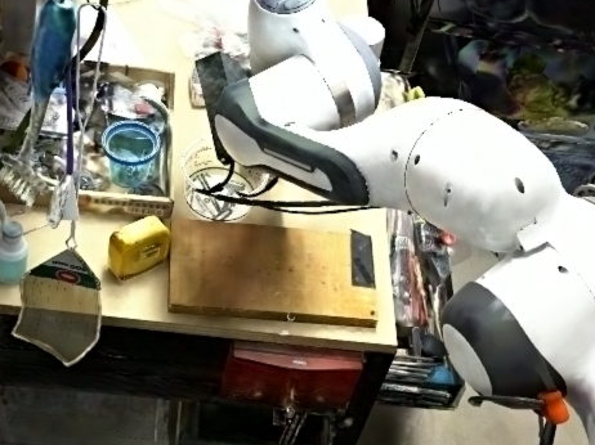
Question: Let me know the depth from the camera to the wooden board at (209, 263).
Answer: About 1.47 metres.

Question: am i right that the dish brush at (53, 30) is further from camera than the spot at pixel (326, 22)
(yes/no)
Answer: No.

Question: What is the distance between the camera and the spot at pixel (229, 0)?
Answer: About 1.81 metres.

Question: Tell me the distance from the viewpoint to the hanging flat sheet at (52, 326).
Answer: About 1.38 metres.

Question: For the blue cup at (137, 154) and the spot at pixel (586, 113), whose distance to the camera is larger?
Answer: The spot at pixel (586, 113).

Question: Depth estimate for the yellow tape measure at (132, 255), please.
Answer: About 1.42 metres.

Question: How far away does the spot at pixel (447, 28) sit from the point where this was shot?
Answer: About 2.42 metres.

